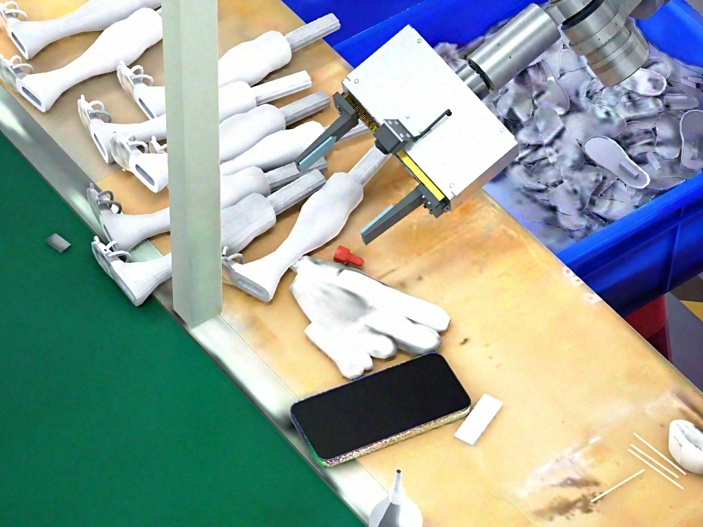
Input: Tell me how far into the scene the white glove at pixel [340, 308] sits, measured from the camera.
Output: 2.41 m
Input: Now find how far the white glove at pixel [340, 308] is from the pale grey-green post at pixel [194, 39].
Output: 0.38 m
Input: Compare the depth of the black phone at pixel [353, 427] and the surface at [681, 291]. Which is farther?
Output: the surface at [681, 291]
Input: The pale grey-green post at pixel [194, 39] closer than 4 m to the lens? True or false?
Output: true
Input: Distance of the surface at [114, 342] from the lens?
Output: 2.40 m
Input: If I'm looking through this camera, how far away is the surface at [343, 158]?
Output: 2.55 m
Input: What's the distance to the surface at [123, 88] from the camera position?
Output: 2.61 m
Input: The surface at [644, 34] and the surface at [520, 233]: which one is nearer to the camera?
Output: the surface at [520, 233]
